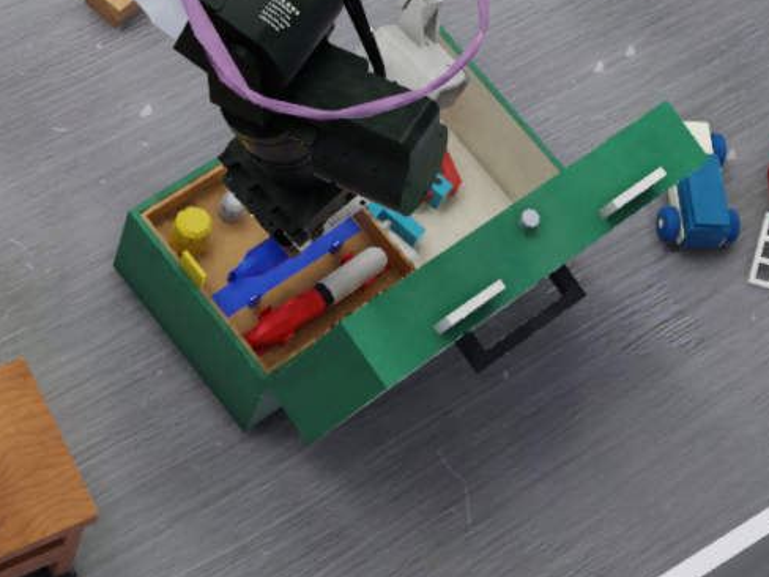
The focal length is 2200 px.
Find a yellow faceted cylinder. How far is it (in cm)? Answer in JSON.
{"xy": [191, 227], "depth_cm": 145.7}
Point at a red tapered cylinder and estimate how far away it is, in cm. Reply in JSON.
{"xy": [286, 319], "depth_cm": 145.0}
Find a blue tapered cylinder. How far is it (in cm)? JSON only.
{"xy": [262, 256], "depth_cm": 142.2}
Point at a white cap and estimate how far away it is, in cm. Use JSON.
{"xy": [364, 262], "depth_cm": 148.6}
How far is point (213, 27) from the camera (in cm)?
117.3
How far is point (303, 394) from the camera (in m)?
1.384
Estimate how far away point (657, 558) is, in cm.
151.7
